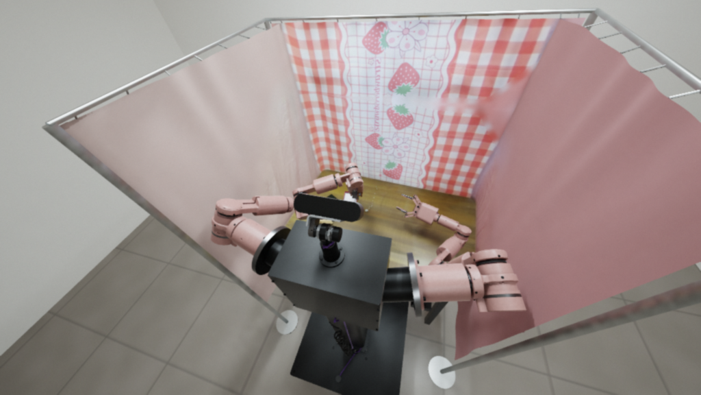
<question>depth of the curtain located at (x=464, y=97)
Answer in meters. Tell me briefly.</question>
<answer>It's roughly 0.951 meters from the lens.</answer>
<question>From the spot at (x=226, y=380), how far is the curtain located at (x=464, y=97), in meters? Tell me briefly.</question>
<answer>Estimated: 2.133 meters.</answer>
<question>How far into the scene is the spot at (x=226, y=380), counting from the camera, in meters? Tell me briefly.</question>
<answer>It's roughly 1.443 meters from the lens.</answer>
